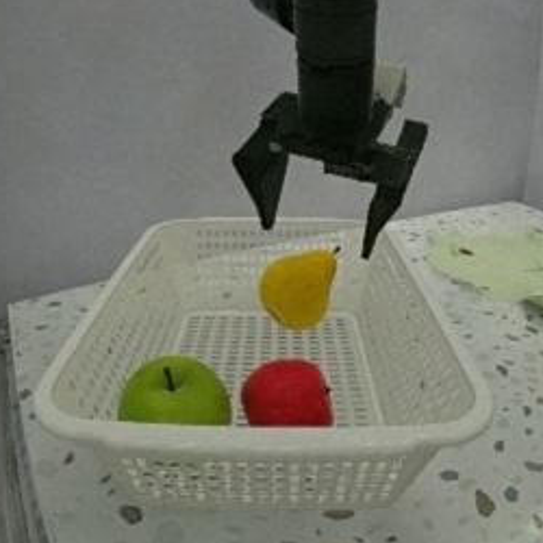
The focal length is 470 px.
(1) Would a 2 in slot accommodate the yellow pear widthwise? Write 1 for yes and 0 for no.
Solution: 0
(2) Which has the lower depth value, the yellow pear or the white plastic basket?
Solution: the white plastic basket
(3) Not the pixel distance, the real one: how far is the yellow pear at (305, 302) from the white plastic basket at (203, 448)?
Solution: 10.1 in
